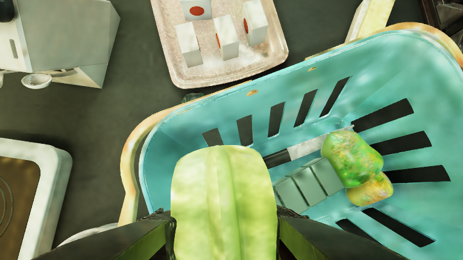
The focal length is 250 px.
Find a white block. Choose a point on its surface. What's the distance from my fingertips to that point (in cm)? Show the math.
Where the fingertips would meet: pixel (225, 215), depth ≈ 12.6 cm
White block: pixel (256, 16), depth ≈ 28.2 cm
Forward = object depth - fingertip depth = 28.2 - 12.6 = 15.6 cm
Right of the fingertips ≈ 3.1 cm
Down from the fingertips ≈ -17.1 cm
Straight-line distance = sqrt(forward^2 + right^2 + down^2) = sqrt(15.6^2 + 3.1^2 + (-17.1)^2) = 23.4 cm
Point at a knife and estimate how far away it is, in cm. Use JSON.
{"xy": [295, 151], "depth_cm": 28.8}
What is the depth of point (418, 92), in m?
0.207
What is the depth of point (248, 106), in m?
0.202
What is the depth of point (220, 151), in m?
0.107
